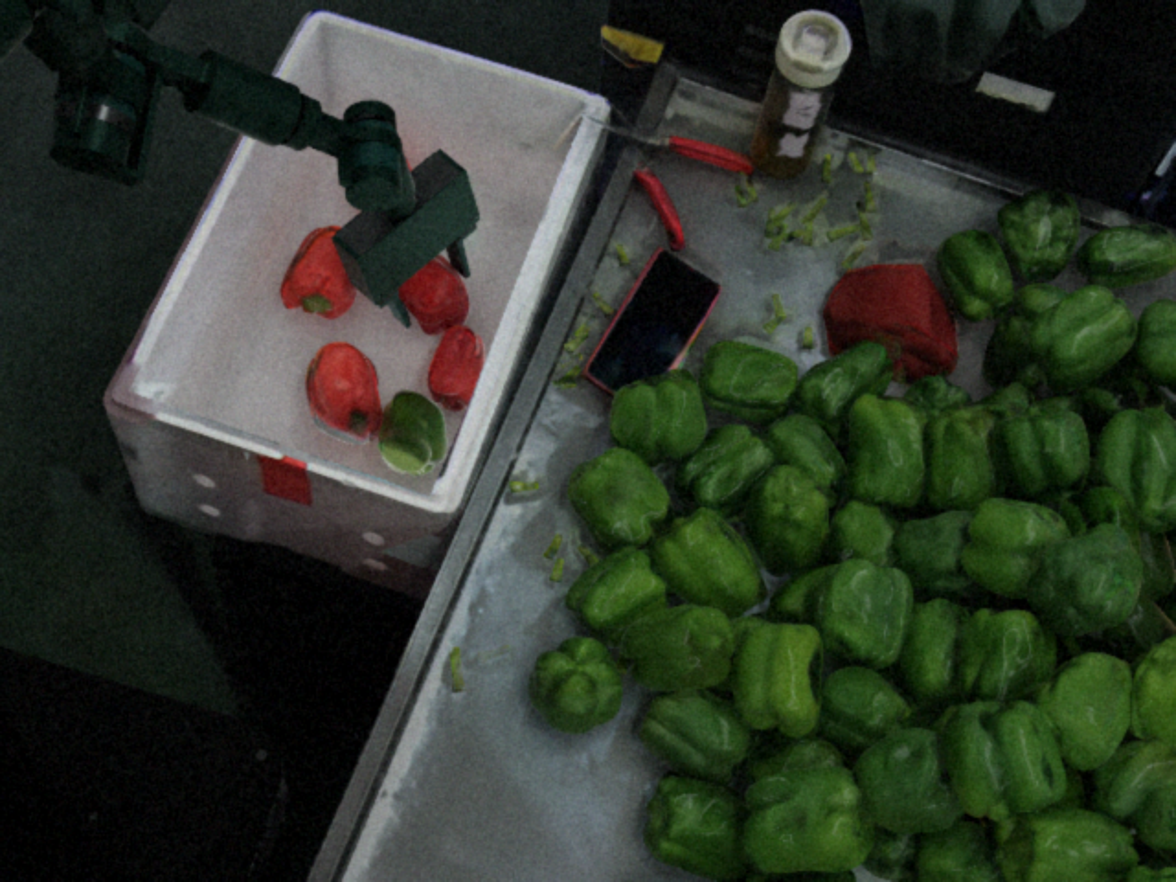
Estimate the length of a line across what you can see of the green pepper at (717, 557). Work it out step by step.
True span ≈ 7.9 cm
Endpoints: (672, 590), (742, 539)
Span in pixels = √((742 - 672)² + (590 - 539)²) = 87 px
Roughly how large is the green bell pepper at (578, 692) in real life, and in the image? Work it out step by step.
True span ≈ 7.7 cm
Endpoints: (556, 648), (595, 726)
Span in pixels = √((595 - 556)² + (726 - 648)²) = 87 px
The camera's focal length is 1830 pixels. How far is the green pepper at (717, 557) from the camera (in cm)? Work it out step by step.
Depth = focal length · true span / span in pixels = 1830 · 7.9 / 87 = 166.2 cm
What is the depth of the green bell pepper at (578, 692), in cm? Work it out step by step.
Depth = focal length · true span / span in pixels = 1830 · 7.7 / 87 = 162.0 cm
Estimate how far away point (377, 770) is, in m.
1.60
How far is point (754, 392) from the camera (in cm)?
177.7
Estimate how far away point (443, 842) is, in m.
1.60
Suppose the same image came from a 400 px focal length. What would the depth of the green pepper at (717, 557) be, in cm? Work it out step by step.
Depth = focal length · true span / span in pixels = 400 · 7.9 / 87 = 36.3 cm
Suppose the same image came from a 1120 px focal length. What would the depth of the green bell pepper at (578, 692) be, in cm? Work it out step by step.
Depth = focal length · true span / span in pixels = 1120 · 7.7 / 87 = 99.1 cm
